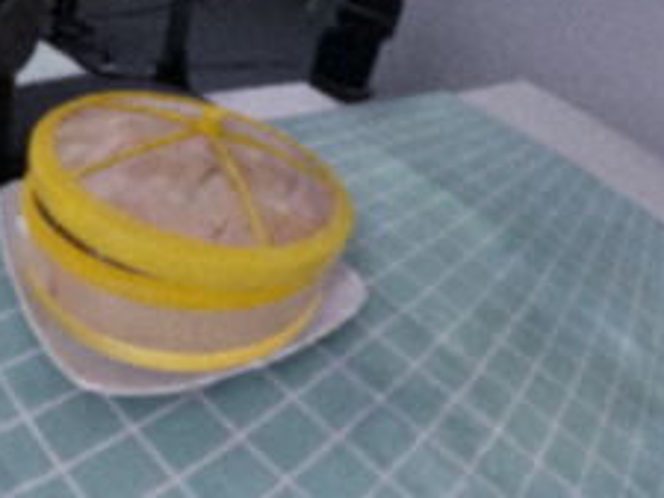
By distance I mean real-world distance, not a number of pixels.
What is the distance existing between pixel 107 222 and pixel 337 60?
0.632m

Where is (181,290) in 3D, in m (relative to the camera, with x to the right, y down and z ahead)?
(-0.076, 0.021, 0.256)

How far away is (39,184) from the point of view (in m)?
0.250

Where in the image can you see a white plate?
(84, 366)

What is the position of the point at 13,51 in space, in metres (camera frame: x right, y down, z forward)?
(-0.237, -0.152, 0.323)

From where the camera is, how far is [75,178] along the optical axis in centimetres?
25.2

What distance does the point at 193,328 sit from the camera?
275 millimetres

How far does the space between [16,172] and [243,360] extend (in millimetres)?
284

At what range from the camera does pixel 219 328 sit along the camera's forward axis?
0.925 feet

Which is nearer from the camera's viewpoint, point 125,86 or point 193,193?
point 193,193

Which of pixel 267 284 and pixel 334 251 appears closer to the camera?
pixel 267 284

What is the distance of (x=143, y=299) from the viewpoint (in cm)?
25.4

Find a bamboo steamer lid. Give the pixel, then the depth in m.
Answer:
(208, 219), 0.266 m

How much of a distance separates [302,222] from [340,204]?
0.049 meters

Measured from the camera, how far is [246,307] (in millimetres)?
277

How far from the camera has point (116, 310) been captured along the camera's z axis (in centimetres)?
26.3

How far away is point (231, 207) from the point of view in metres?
0.280
